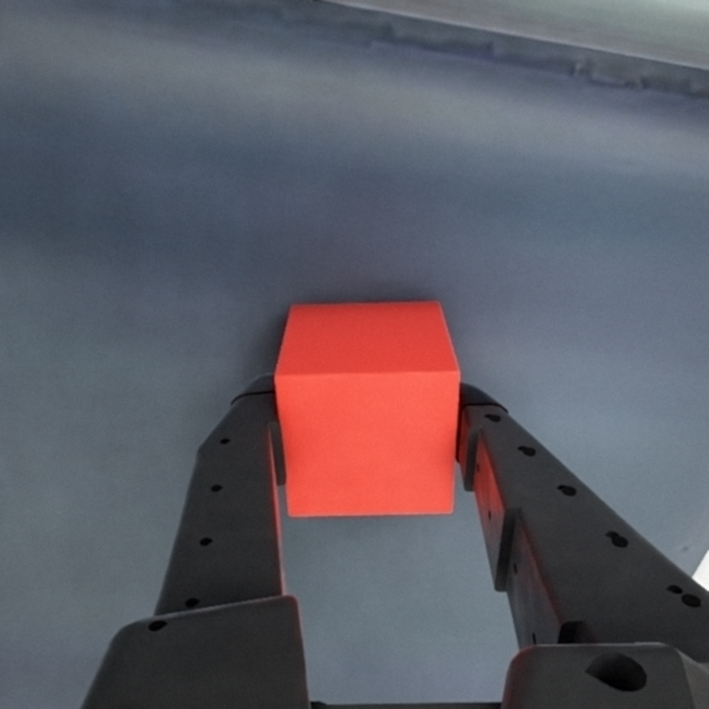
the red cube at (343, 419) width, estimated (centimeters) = 3.0
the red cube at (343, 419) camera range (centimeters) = 10.5
